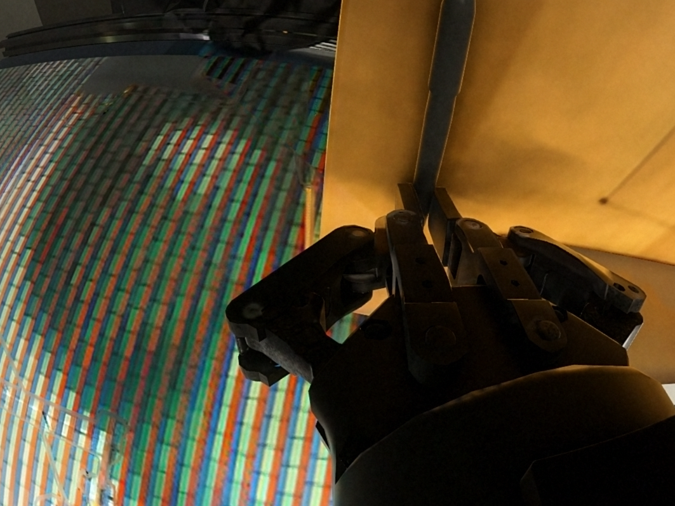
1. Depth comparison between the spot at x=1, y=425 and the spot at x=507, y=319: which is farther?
the spot at x=1, y=425
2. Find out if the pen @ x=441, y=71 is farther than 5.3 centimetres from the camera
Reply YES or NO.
YES
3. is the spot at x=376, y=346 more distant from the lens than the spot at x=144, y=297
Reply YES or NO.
NO
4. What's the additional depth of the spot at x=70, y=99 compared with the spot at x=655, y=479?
78.5 centimetres
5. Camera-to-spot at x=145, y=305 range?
57.0 centimetres
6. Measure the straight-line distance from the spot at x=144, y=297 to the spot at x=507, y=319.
62.4 centimetres
